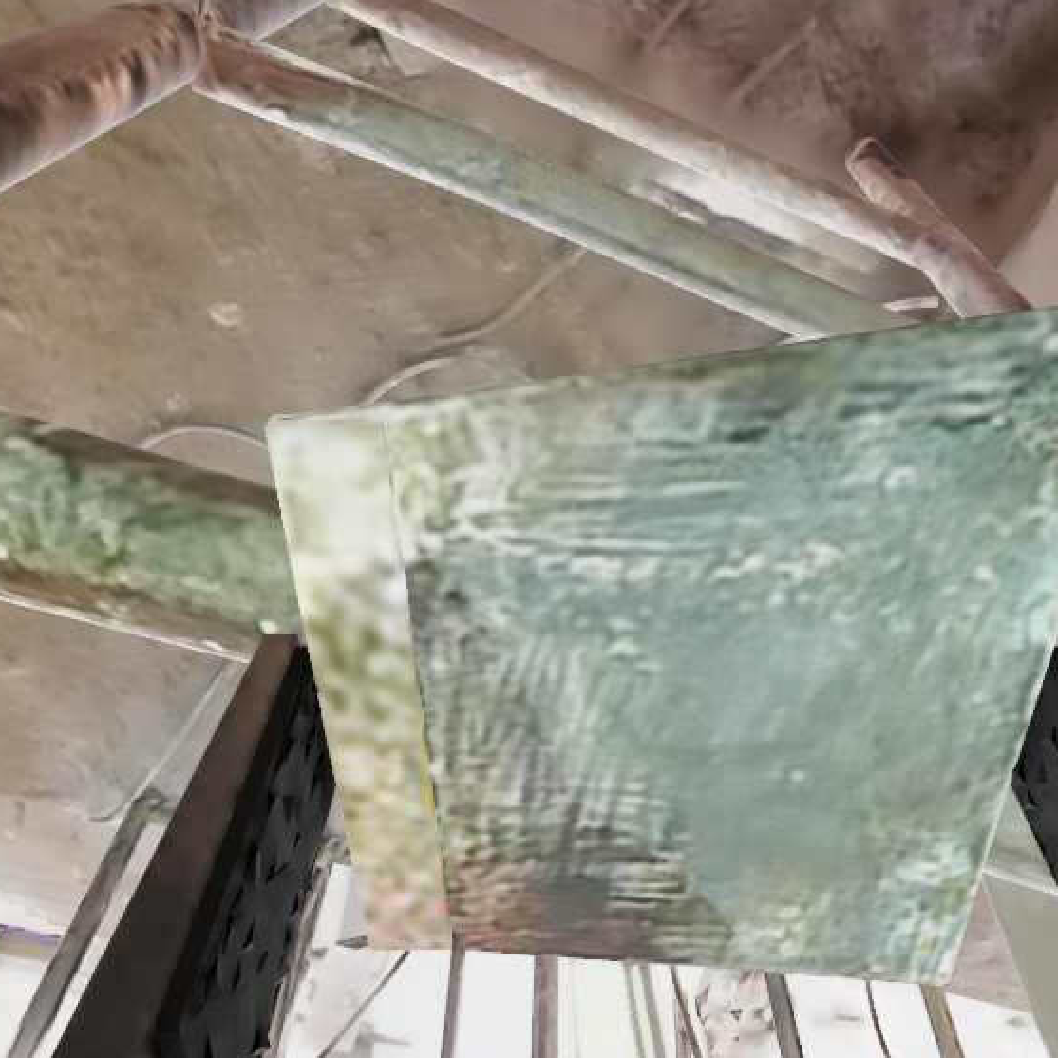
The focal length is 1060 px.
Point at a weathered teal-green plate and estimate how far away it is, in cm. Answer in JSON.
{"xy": [498, 637], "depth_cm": 12.2}
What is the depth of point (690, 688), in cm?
12.7
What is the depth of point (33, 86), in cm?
38.2
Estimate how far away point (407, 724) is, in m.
0.128
